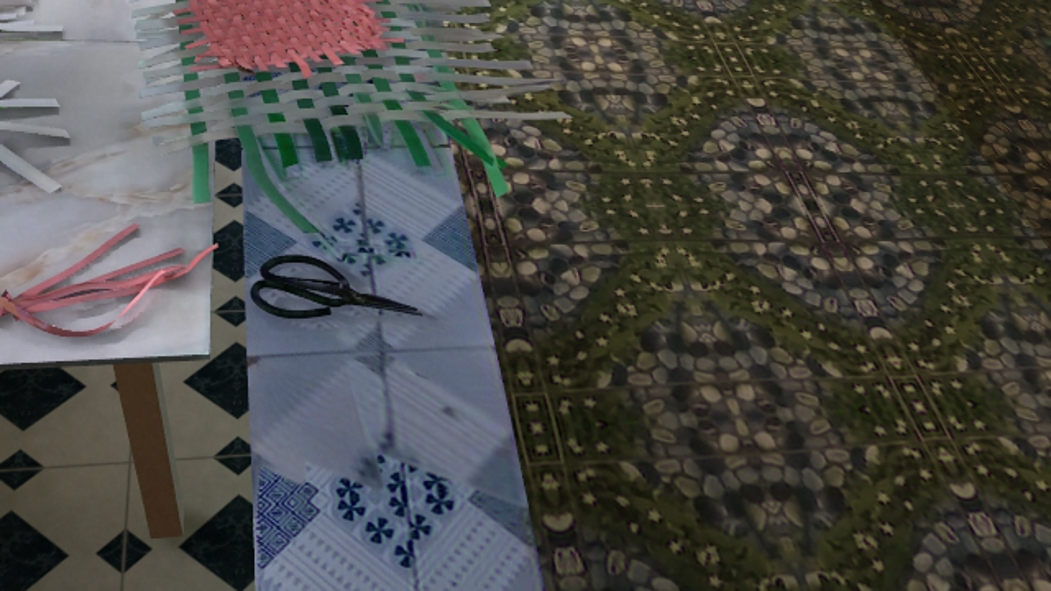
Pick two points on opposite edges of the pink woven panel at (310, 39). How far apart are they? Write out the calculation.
True size ~ 24.8 cm
Endpoints: (200, 39), (403, 39)
Size in the image = 403 - 200 = 203 px
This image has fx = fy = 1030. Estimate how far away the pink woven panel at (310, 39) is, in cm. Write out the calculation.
Distance from the camera = focal length * true size / size in the image = 1030 * 24.8 / 203 = 125.8 cm
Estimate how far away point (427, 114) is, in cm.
122.6
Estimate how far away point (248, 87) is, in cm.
121.5
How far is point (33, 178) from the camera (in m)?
1.22
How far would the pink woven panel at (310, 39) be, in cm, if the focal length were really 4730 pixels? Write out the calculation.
Distance from the camera = focal length * true size / size in the image = 4730 * 24.8 / 203 = 577.9 cm
